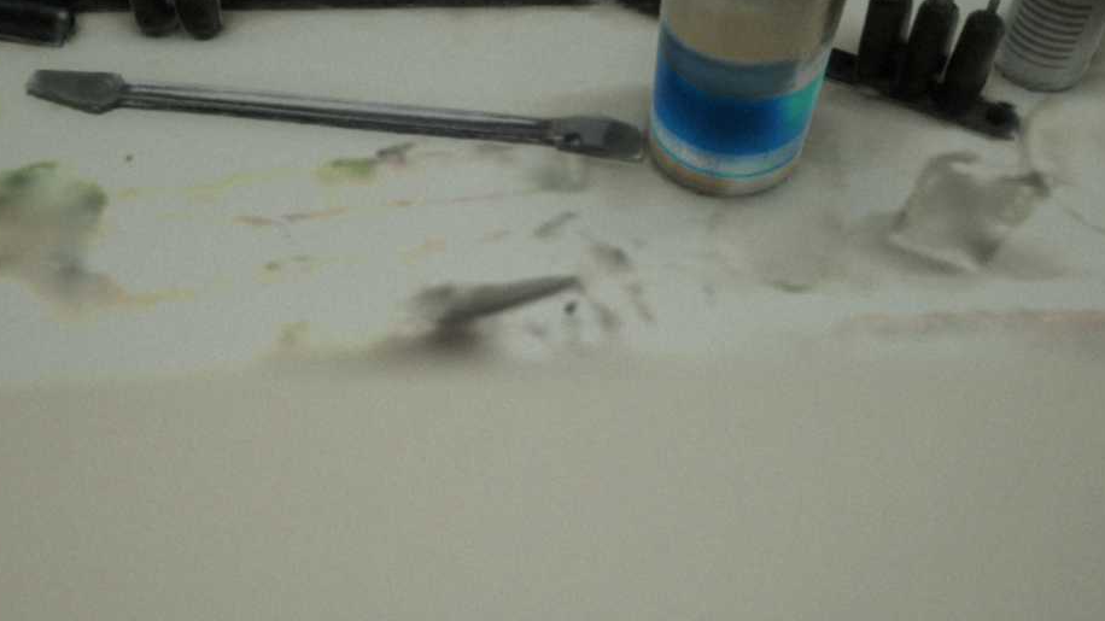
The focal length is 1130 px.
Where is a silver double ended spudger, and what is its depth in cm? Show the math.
Position in the image: (577, 132)
Edges: (26, 82), (645, 137)
Apparent span = sqrt((645 - 26)^2 + (137 - 82)^2) = 621 px
Physical span: about 18.0 cm
Depth = focal length * physical span / apparent span = 1130 * 18.0 / 621 = 32.8 cm
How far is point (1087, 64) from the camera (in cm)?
33.2
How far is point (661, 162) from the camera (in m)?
0.312
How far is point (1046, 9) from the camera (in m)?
0.316
